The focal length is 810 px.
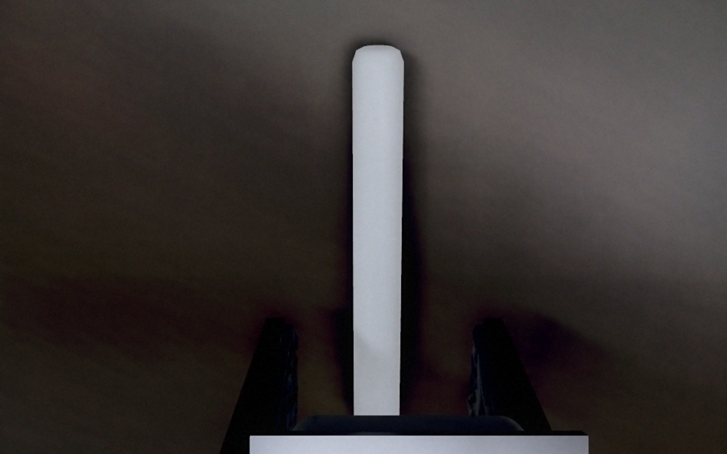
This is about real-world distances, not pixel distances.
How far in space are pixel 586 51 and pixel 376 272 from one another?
66 millimetres

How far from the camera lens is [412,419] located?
8.0 cm

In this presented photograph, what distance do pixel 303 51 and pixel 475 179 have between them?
1.90 inches

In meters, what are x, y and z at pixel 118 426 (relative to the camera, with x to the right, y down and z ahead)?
(-0.064, 0.052, 0.211)

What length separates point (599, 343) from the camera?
202 mm

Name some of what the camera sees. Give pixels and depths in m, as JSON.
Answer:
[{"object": "white straw", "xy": [375, 98], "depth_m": 0.168}]

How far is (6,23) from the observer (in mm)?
174

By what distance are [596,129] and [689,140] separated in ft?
0.07

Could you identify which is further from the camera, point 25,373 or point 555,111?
point 25,373

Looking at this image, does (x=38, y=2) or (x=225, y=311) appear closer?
(x=38, y=2)

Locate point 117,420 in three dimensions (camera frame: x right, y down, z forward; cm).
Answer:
(-6.4, 5.0, 21.0)

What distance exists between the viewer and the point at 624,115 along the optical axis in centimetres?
18.1

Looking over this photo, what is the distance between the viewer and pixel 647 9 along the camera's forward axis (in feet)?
0.57

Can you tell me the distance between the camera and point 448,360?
204 mm

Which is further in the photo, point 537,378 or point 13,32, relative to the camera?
point 537,378

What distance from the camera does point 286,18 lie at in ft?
0.57

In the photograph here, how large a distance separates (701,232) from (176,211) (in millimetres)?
123

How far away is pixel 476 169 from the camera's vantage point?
185 millimetres
